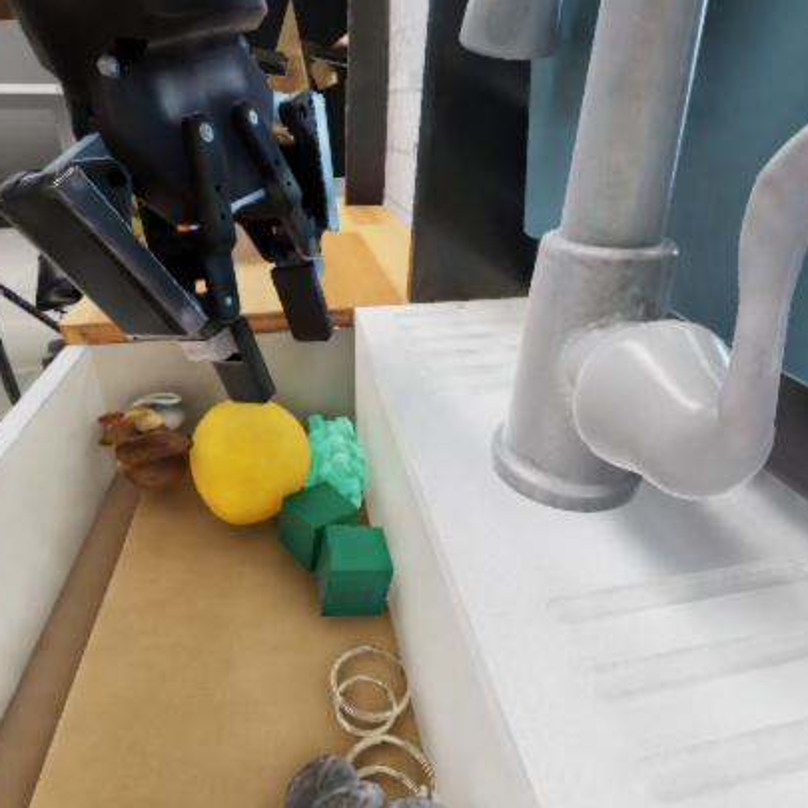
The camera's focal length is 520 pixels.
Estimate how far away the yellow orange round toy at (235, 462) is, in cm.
26.2
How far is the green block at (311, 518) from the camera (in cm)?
26.7
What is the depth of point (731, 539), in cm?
14.8
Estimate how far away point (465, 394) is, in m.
0.226
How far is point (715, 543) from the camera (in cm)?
14.6
